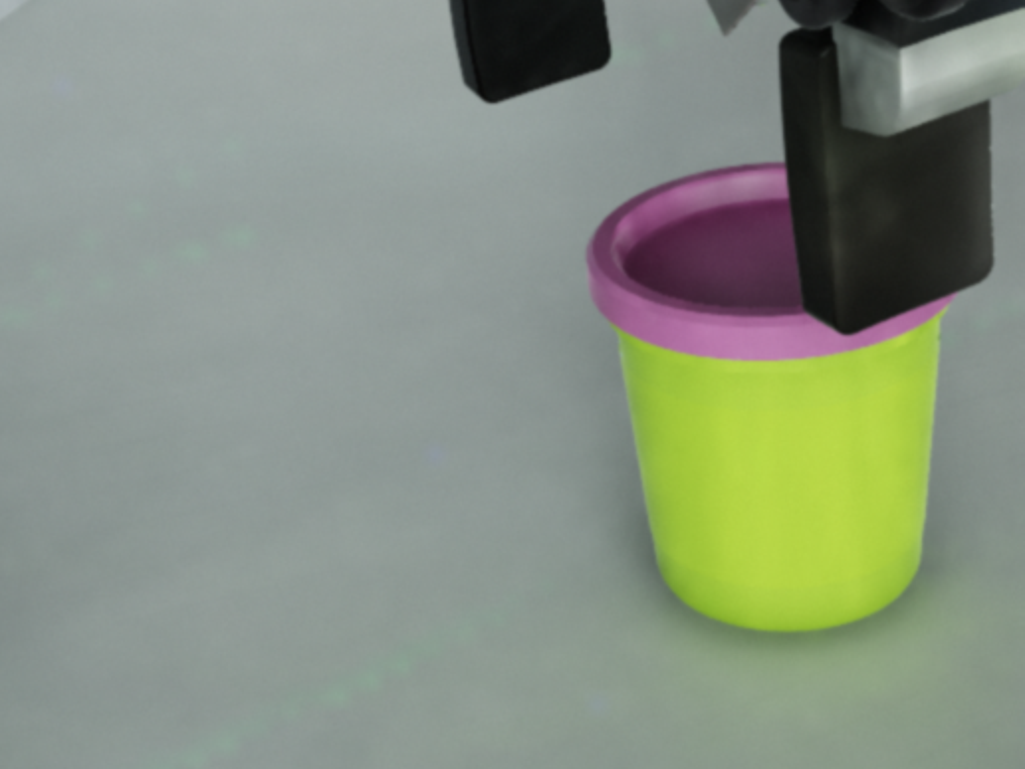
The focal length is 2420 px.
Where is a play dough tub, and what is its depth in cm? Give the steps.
Location: (732, 506)
Opposite edges: (642, 478), (929, 464)
Span in pixels = √((929 − 642)² + (478 − 464)²) = 287 px
Real span ≈ 3.9 cm
Distance from the camera = focal length × real span / span in pixels = 2420 × 3.9 / 287 = 32.9 cm
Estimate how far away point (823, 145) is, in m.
0.260
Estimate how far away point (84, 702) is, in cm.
34.1
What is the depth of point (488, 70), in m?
0.346
